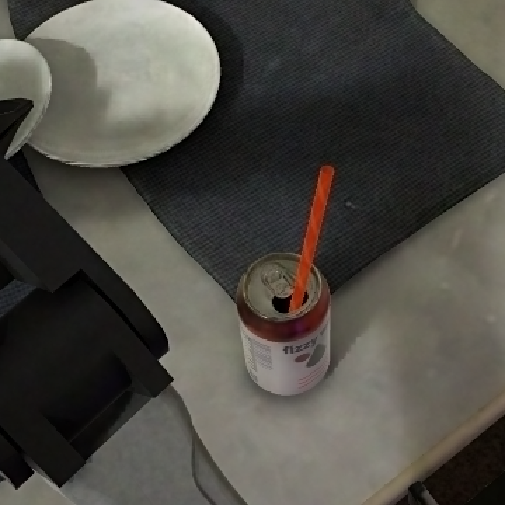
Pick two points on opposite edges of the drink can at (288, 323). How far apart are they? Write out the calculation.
Physical span ≈ 6.3 cm
Edges: (240, 323), (329, 323)
Span in pixels = 329 − 240 = 89 px
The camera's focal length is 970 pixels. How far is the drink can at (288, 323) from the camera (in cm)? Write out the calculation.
Depth = focal length × physical span ÷ span in pixels = 970 × 6.3 ÷ 89 = 68.7 cm
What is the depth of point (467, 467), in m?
1.506
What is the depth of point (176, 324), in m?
0.783
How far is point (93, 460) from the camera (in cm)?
41.8
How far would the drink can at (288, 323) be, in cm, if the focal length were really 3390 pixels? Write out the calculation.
Depth = focal length × physical span ÷ span in pixels = 3390 × 6.3 ÷ 89 = 240.0 cm
